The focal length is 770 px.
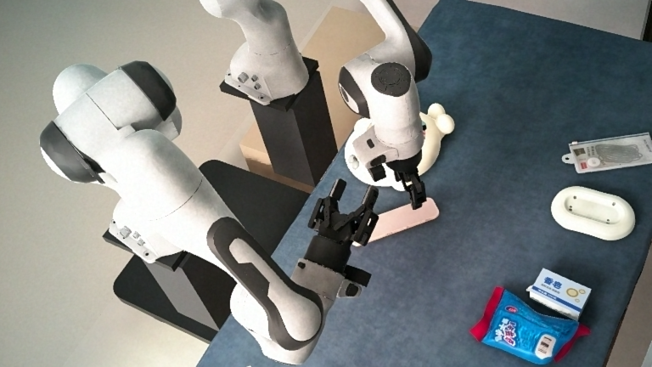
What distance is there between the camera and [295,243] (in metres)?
1.708

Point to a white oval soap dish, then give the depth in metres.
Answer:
(592,221), 1.598 metres

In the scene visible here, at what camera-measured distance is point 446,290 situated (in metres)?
1.582

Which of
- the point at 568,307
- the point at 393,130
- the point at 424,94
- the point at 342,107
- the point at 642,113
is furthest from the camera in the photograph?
the point at 342,107

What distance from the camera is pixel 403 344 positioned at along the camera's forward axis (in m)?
1.528

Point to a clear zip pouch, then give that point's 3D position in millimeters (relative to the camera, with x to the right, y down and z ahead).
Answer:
[592,151], at (592, -71, 1719)

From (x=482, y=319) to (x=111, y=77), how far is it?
0.830 metres

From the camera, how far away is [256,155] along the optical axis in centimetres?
258.5

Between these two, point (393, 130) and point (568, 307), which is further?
point (568, 307)

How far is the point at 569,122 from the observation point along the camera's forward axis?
5.856 ft

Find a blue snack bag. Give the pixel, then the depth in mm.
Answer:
[529, 335], 1458 mm

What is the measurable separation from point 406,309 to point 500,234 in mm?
263

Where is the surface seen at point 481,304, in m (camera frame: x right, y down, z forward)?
(0.313, 0.243, 1.552)

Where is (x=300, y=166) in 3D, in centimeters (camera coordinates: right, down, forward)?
(-7.3, -4.9, 216.3)

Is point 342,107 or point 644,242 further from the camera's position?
point 342,107

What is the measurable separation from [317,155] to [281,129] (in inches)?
6.32

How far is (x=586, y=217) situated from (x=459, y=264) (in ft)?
0.916

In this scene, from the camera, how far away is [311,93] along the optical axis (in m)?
2.009

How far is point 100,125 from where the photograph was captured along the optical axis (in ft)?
3.700

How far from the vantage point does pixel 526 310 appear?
1.494m
